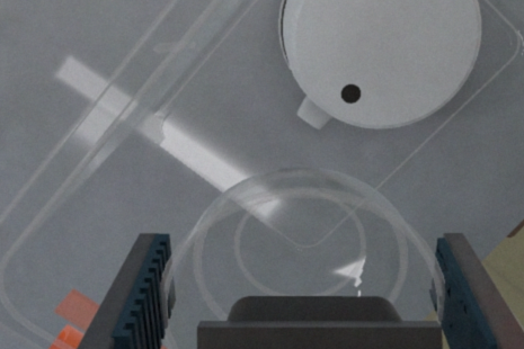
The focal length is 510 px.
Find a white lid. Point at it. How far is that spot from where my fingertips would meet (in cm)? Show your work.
Where the fingertips would meet: pixel (301, 267), depth ≈ 15.4 cm
White lid: pixel (346, 20), depth ≈ 21.6 cm
Forward = object depth − fingertip depth = 21.6 − 15.4 = 6.2 cm
Right of the fingertips ≈ 2.0 cm
Down from the fingertips ≈ -8.6 cm
Distance = √(forward² + right² + down²) = √(6.2² + 2.0² + (-8.6)²) = 10.8 cm
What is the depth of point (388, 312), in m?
0.066
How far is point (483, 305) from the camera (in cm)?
12.1
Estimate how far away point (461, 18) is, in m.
0.216
